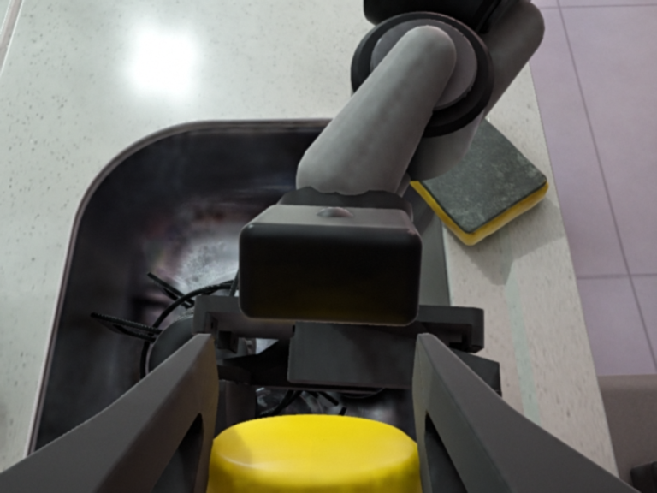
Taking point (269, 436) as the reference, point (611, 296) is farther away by 119.3 cm.
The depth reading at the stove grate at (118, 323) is 48.7 cm.
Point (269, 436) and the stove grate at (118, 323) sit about 40.7 cm from each other.
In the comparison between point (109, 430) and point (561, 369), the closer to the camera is point (109, 430).
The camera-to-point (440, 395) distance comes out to 9.0 cm.
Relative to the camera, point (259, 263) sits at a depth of 13.6 cm.
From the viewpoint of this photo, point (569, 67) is 159.7 cm away.
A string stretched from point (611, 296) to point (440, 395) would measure 135.6 cm.
